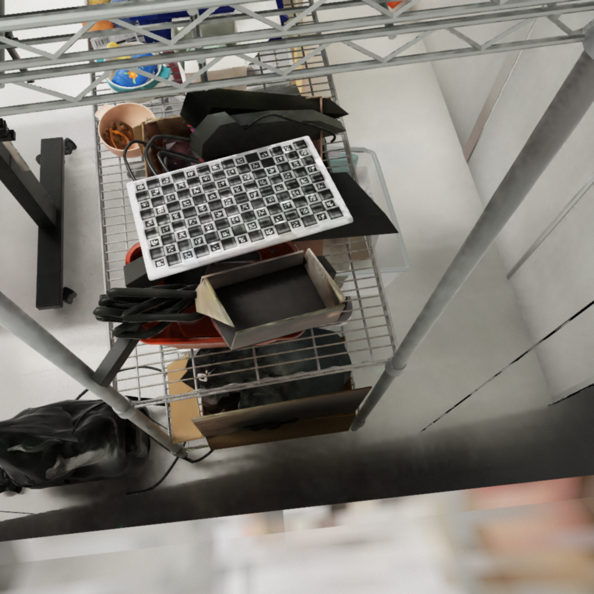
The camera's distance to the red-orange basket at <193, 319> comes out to 33 inches.
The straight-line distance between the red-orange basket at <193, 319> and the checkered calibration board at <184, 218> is 6 inches.
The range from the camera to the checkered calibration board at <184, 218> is 34 inches.
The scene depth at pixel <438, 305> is 32 inches.
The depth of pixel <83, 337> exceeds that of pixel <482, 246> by 49 inches.
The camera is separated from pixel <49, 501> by 67 inches.
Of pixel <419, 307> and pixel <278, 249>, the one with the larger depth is pixel <419, 307>.
